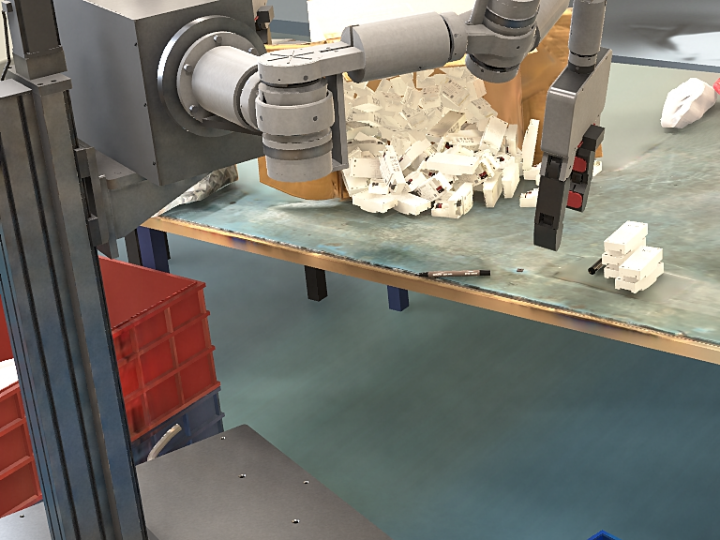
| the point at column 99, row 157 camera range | 7.4 feet |
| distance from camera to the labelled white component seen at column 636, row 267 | 7.8 feet |
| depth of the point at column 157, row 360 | 10.3 feet |
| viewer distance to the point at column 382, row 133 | 10.2 feet |
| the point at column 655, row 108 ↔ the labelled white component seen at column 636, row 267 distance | 3.0 feet |
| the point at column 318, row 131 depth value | 6.1 feet |
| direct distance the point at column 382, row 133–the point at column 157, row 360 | 2.2 feet |
